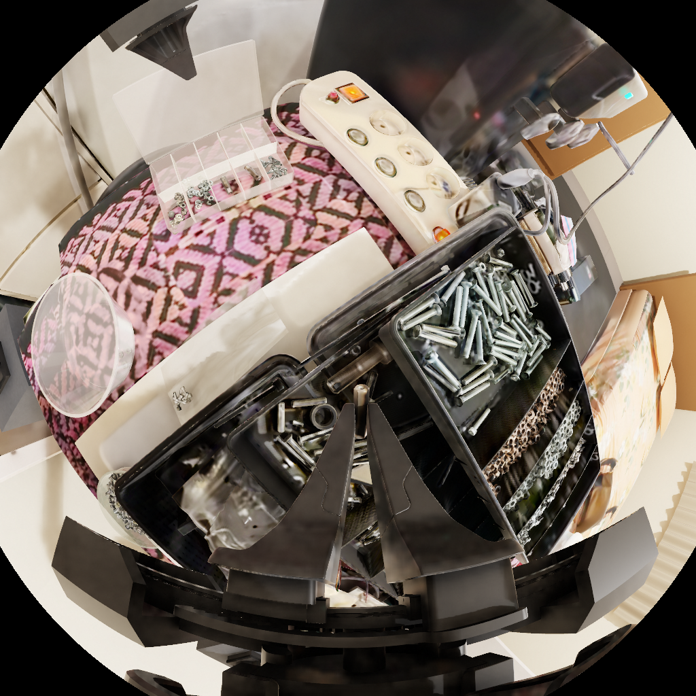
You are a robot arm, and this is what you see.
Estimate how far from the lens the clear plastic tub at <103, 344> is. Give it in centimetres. 19.8 centimetres.
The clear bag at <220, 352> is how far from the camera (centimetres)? 20.9 centimetres.
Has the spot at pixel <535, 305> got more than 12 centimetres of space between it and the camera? Yes.
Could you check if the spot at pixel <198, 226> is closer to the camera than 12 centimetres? No.
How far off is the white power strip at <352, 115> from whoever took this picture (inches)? 8.4 inches.
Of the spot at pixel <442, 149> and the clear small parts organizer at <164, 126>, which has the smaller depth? The clear small parts organizer at <164, 126>.
